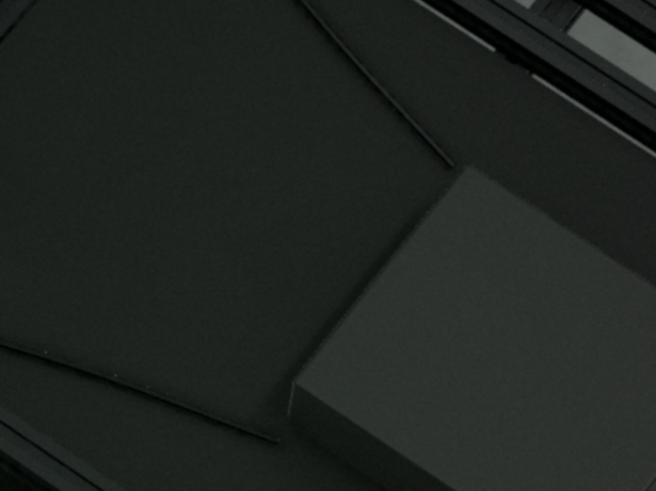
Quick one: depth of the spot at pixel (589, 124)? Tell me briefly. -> The spot at pixel (589, 124) appears at a camera distance of 4.62 m.
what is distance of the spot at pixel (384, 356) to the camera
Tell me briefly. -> The range from the camera to the spot at pixel (384, 356) is 4.44 m.
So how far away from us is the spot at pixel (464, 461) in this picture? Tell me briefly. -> From where the picture was taken, the spot at pixel (464, 461) is about 4.41 m away.
